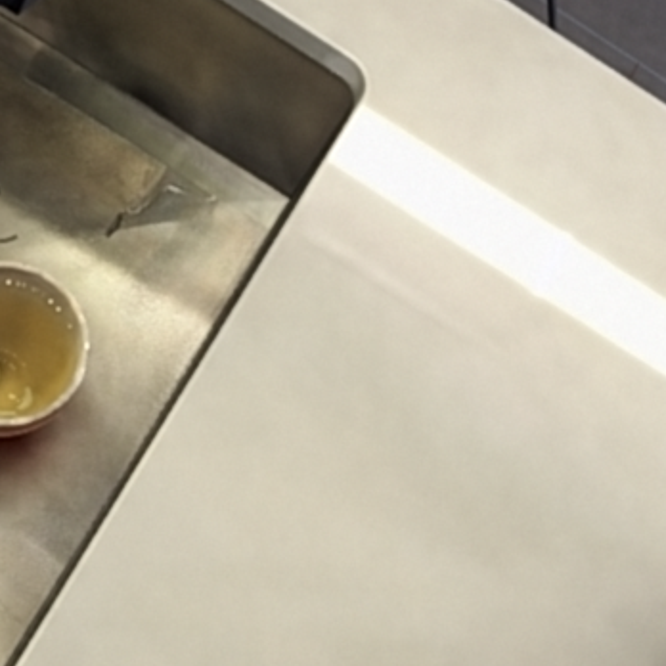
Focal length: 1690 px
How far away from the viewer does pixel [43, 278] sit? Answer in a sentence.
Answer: The camera is separated from pixel [43, 278] by 91cm.
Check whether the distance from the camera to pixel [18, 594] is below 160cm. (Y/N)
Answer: Y.
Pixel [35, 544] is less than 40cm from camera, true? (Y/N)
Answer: N.
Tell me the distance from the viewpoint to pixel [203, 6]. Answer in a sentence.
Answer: Seen from the camera, pixel [203, 6] lies at a depth of 91cm.
